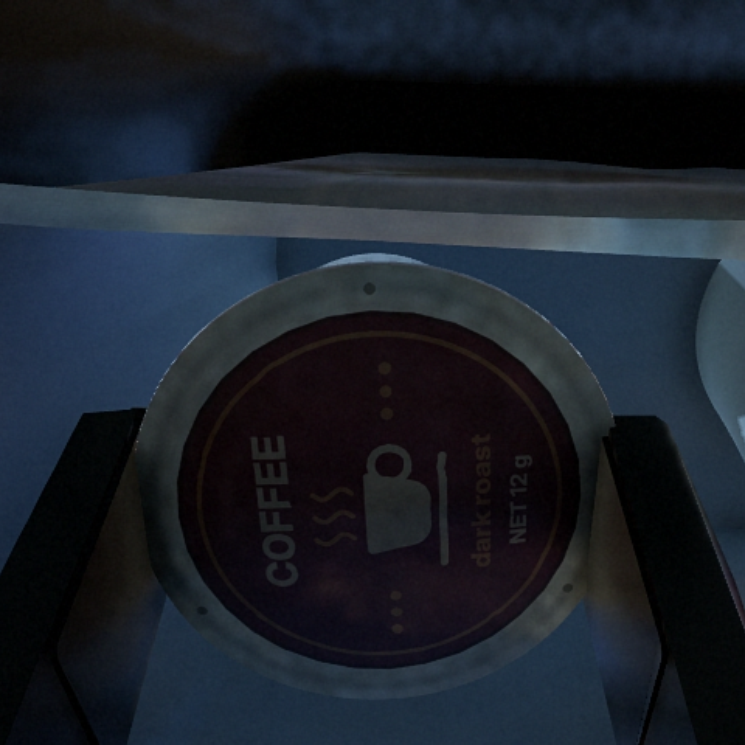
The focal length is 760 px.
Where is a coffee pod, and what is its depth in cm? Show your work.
Pixel: (294, 481)
Endpoints: (138, 435), (592, 516)
Apparent span = √((592 − 138)² + (516 − 435)²) = 461 px
Physical span ≈ 4.7 cm
Depth = focal length × physical span ÷ apparent span = 760 × 4.7 ÷ 461 = 7.7 cm
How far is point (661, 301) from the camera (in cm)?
19.3
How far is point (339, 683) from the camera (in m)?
0.087
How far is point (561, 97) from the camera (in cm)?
18.5
